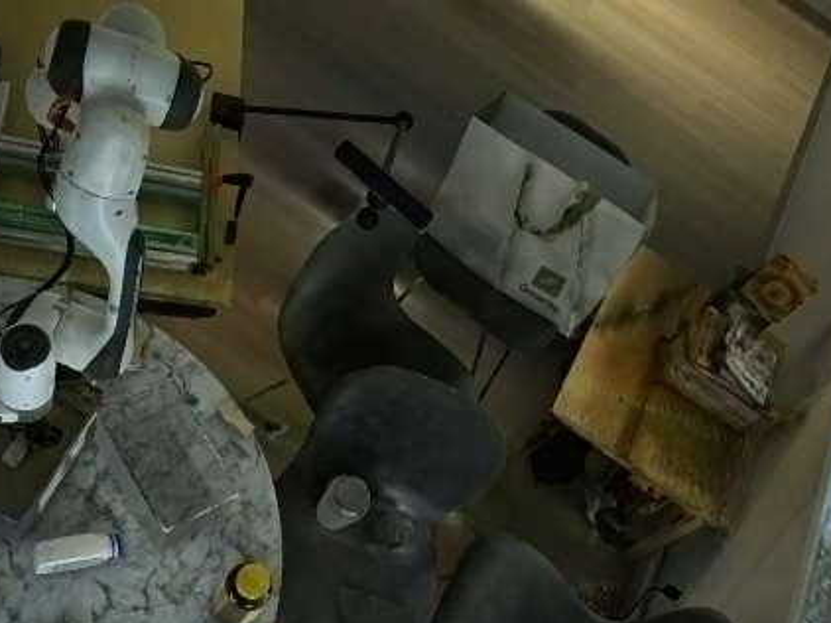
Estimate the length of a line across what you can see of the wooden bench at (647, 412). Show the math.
Actual size ≈ 58.1 cm
Opposite edges: (573, 360), (744, 481)
Size in pixels = √((744 - 573)² + (481 - 360)²) = 209 px
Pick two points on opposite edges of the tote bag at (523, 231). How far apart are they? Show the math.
Actual size ≈ 52.3 cm
Opposite edges: (442, 183), (612, 284)
Size in pixels = √((612 - 442)² + (284 - 183)²) = 198 px
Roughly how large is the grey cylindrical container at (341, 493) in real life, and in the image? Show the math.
Actual size ≈ 12.8 cm
Opposite edges: (317, 513), (367, 488)
Size in pixels = √((367 - 317)² + (513 - 488)²) = 56 px
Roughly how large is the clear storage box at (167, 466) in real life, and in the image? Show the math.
Actual size ≈ 27.3 cm
Opposite edges: (127, 394), (202, 529)
Size in pixels = √((202 - 127)² + (529 - 394)²) = 154 px
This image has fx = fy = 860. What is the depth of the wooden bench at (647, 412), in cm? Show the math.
Depth = focal length × actual size / size in pixels = 860 × 58.1 / 209 = 239.1 cm
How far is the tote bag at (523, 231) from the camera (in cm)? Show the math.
Depth = focal length × actual size / size in pixels = 860 × 52.3 / 198 = 227.2 cm
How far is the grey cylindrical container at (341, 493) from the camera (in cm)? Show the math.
Depth = focal length × actual size / size in pixels = 860 × 12.8 / 56 = 196.6 cm
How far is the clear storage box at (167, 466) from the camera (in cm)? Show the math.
Depth = focal length × actual size / size in pixels = 860 × 27.3 / 154 = 152.5 cm
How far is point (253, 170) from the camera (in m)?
2.991
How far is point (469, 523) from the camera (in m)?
2.591
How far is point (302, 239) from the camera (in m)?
2.912
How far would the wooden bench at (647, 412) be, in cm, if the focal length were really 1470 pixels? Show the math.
Depth = focal length × actual size / size in pixels = 1470 × 58.1 / 209 = 408.6 cm
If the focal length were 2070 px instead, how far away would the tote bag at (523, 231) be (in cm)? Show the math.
Depth = focal length × actual size / size in pixels = 2070 × 52.3 / 198 = 546.8 cm
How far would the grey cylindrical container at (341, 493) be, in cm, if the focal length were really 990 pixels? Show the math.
Depth = focal length × actual size / size in pixels = 990 × 12.8 / 56 = 226.3 cm
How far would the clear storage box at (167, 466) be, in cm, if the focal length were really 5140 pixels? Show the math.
Depth = focal length × actual size / size in pixels = 5140 × 27.3 / 154 = 911.2 cm
